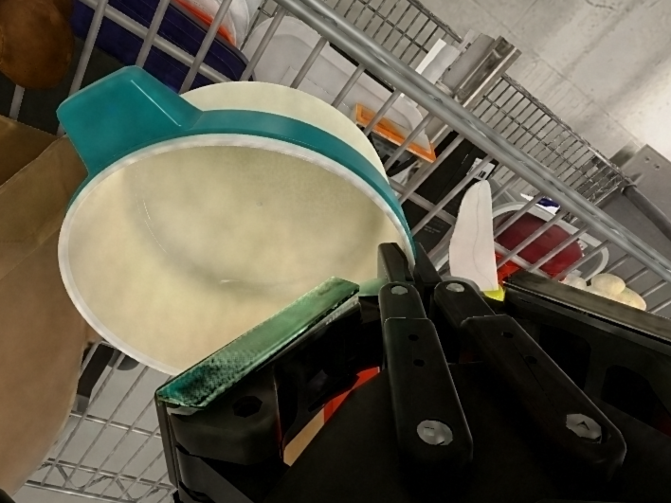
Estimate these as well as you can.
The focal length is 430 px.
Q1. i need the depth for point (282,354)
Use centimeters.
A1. 10.1 centimeters

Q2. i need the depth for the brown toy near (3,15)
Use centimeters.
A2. 14.2 centimeters

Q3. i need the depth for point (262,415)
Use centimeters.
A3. 8.2 centimeters

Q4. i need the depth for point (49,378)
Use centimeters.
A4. 26.6 centimeters

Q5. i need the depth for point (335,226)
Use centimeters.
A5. 21.0 centimeters

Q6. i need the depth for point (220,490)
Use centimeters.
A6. 8.3 centimeters

